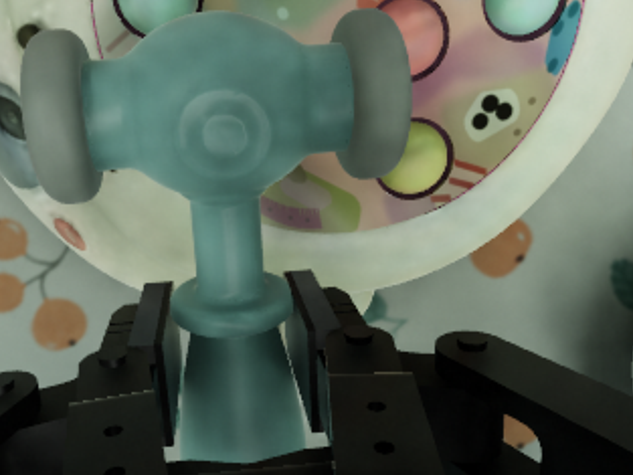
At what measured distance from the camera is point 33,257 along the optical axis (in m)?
0.239

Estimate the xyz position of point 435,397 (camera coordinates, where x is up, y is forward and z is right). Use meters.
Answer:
(-0.026, 0.112, 0.019)

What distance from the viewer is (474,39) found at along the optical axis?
7.72 inches

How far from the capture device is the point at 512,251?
27.2cm

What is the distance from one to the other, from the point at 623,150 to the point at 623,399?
192 mm

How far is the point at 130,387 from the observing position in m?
0.103

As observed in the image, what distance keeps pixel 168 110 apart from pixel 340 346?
0.051 meters

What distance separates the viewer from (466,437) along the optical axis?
0.114 metres

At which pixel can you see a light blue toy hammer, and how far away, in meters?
(221, 120), 0.114 meters

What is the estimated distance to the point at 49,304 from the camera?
245 millimetres

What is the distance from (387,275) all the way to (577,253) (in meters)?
0.098

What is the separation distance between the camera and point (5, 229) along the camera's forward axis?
0.767 ft

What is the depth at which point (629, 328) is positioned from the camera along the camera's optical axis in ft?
0.947

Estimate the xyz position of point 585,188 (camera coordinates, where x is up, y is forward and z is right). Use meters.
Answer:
(0.019, 0.269, 0.102)
